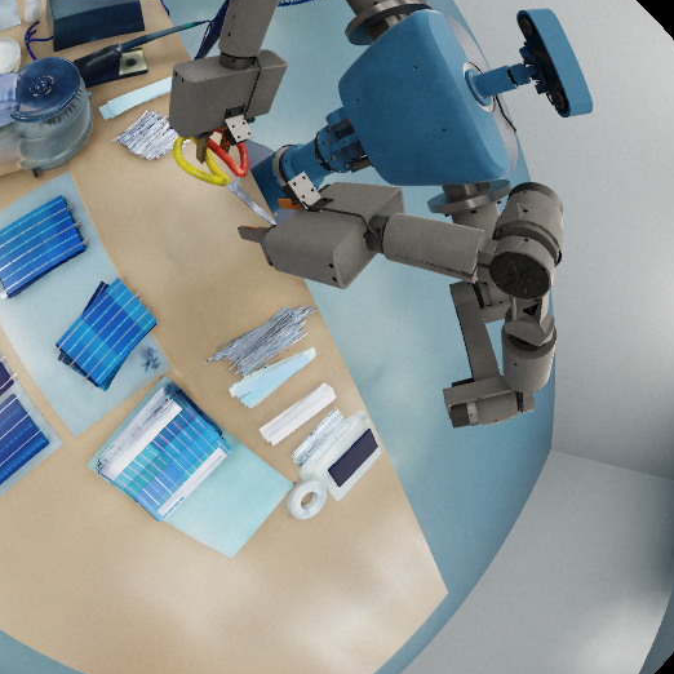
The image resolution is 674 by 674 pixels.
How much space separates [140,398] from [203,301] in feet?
0.730

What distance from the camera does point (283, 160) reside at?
749 mm

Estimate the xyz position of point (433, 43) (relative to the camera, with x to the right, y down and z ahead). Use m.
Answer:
(0.146, -0.414, 0.319)

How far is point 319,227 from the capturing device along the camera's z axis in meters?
0.288

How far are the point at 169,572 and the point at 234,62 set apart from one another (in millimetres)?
943

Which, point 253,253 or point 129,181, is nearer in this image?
point 129,181

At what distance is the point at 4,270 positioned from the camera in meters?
0.326

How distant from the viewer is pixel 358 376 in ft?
6.303

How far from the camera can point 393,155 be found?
51.0cm

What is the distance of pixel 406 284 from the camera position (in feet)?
7.026

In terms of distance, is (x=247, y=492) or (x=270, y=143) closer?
(x=247, y=492)

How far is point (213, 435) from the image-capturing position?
594 millimetres

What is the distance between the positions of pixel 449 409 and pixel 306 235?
34.5 cm

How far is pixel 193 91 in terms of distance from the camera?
0.796 feet

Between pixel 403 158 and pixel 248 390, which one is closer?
pixel 403 158

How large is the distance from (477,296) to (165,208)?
62.5cm

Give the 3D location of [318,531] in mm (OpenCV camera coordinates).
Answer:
(-46, 566, 840)
